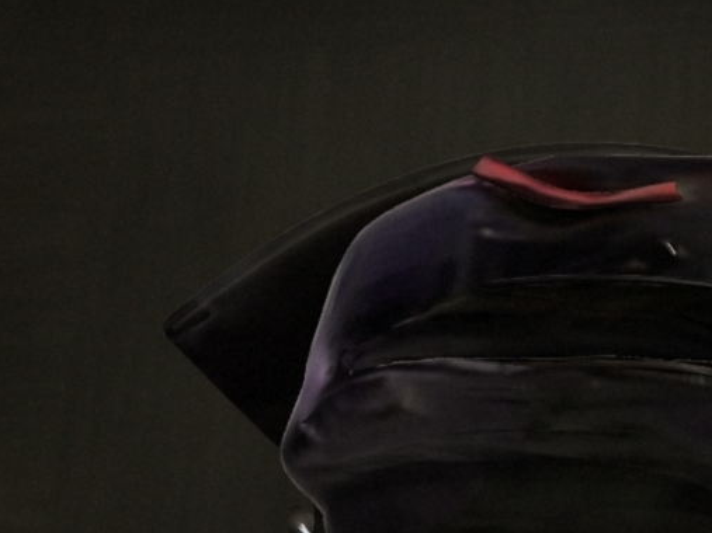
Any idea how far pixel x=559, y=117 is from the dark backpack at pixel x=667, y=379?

approximately 1.19 metres

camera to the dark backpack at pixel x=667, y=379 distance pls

approximately 1.62 metres

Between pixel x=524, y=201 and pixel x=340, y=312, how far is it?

approximately 0.11 metres

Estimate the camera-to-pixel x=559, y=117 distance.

approximately 2.80 metres

